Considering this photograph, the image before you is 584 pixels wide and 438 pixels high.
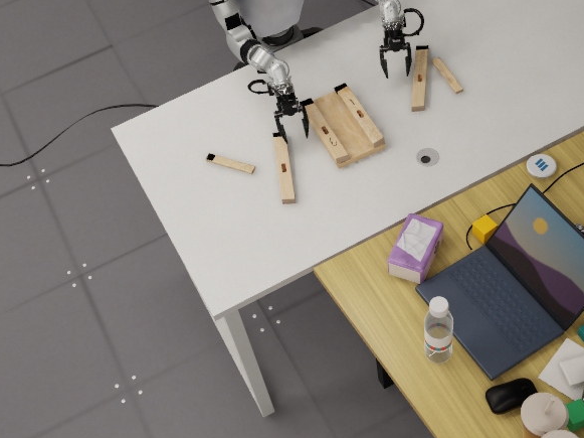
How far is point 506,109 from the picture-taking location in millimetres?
2385

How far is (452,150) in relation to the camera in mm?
2329

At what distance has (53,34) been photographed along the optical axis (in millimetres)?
3860

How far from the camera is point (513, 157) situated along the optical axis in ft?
7.52

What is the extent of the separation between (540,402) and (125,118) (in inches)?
89.48

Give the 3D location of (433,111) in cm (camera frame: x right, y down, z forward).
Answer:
(38.2, -29.0, 241.2)

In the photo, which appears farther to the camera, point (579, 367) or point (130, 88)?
point (130, 88)

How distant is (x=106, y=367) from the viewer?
2947mm

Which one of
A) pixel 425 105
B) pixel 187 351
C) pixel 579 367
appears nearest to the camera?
pixel 579 367

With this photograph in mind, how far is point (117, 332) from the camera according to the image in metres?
3.02

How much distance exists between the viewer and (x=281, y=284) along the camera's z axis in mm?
2180

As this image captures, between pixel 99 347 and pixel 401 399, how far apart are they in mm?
1018

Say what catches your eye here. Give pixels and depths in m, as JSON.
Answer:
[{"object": "long wooden block", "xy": [283, 165], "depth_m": 2.357}, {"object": "laptop", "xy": [510, 271], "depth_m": 2.089}, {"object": "tissue", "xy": [411, 244], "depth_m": 2.103}]

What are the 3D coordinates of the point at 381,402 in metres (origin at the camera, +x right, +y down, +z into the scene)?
(0.276, 0.564, 2.756)

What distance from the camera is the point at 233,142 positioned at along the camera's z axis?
8.001ft

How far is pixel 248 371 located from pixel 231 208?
0.49 metres

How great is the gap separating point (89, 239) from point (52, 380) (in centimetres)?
55.3

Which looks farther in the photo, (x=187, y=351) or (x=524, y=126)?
(x=187, y=351)
